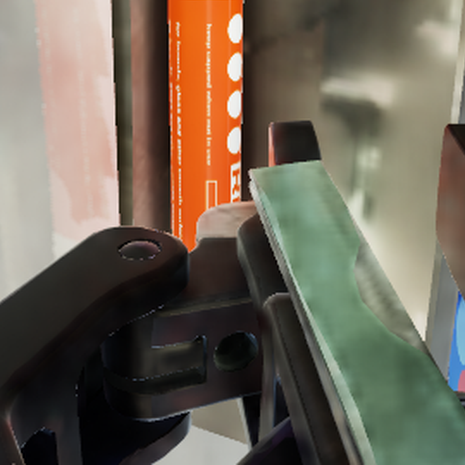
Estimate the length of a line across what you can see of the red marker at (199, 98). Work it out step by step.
Actual size ≈ 1.6 cm
Opposite edges: (170, 98), (240, 98)
Size in the image = 240 - 170 = 70 px
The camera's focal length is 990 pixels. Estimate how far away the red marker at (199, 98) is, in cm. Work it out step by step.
Depth = focal length · actual size / size in the image = 990 · 1.6 / 70 = 22.6 cm
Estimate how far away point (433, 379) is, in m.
0.082
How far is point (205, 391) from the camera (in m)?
0.124
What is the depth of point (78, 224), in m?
0.215
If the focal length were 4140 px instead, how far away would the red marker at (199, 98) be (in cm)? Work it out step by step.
Depth = focal length · actual size / size in the image = 4140 · 1.6 / 70 = 94.6 cm
